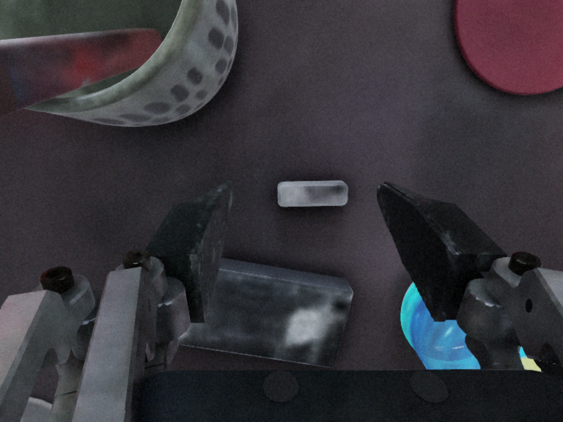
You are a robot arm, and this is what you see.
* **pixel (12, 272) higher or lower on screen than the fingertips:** lower
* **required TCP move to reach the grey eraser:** left: 0.2 centimeters, down: 2.5 centimeters, forward: 5.1 centimeters
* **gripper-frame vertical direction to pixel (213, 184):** down
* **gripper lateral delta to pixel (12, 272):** left: 17.6 centimeters
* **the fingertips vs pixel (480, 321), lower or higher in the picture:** higher
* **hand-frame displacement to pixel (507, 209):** right: 12.9 centimeters, down: 4.1 centimeters, forward: 6.1 centimeters
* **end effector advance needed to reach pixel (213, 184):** 6.3 centimeters
